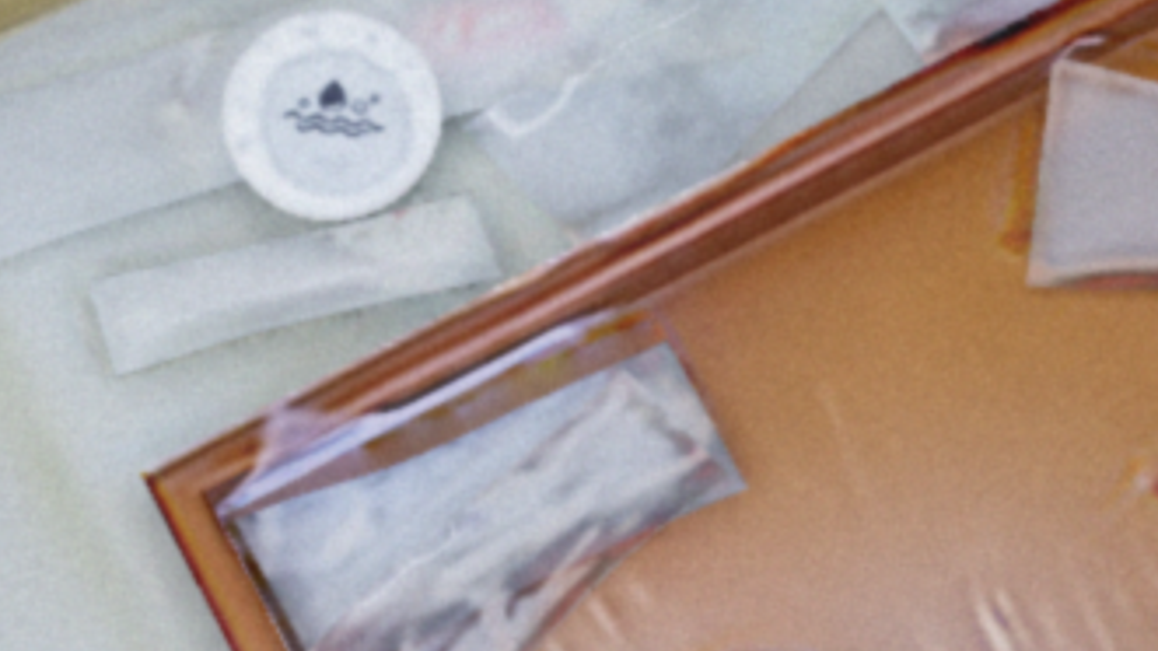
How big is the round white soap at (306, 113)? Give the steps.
Actual size ≈ 4.2 cm
Edge pixels: (221, 113), (439, 113)
Size in pixels = 439 - 221 = 218 px
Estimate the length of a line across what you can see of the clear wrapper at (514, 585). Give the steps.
Actual size ≈ 2.8 cm
Edge pixels: (448, 518), (555, 626)
Size in pixels = √((555 - 448)² + (626 - 518)²) = 152 px
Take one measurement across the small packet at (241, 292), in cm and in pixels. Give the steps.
Actual size ≈ 7.6 cm
Edge pixels: (101, 329), (485, 228)
Size in pixels = √((485 - 101)² + (329 - 228)²) = 397 px
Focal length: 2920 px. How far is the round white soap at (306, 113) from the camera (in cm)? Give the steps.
Distance from the camera = focal length · actual size / size in pixels = 2920 · 4.2 / 218 = 56.3 cm
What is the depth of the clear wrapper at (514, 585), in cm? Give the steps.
Distance from the camera = focal length · actual size / size in pixels = 2920 · 2.8 / 152 = 53.8 cm
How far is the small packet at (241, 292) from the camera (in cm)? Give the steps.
Distance from the camera = focal length · actual size / size in pixels = 2920 · 7.6 / 397 = 55.9 cm
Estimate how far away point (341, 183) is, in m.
0.560
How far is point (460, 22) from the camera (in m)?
0.573
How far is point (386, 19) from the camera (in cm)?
57.5
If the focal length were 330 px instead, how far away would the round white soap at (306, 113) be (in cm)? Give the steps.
Distance from the camera = focal length · actual size / size in pixels = 330 · 4.2 / 218 = 6.4 cm
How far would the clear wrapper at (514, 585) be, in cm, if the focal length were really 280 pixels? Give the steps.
Distance from the camera = focal length · actual size / size in pixels = 280 · 2.8 / 152 = 5.2 cm
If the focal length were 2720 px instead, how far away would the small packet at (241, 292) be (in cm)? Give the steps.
Distance from the camera = focal length · actual size / size in pixels = 2720 · 7.6 / 397 = 52.1 cm
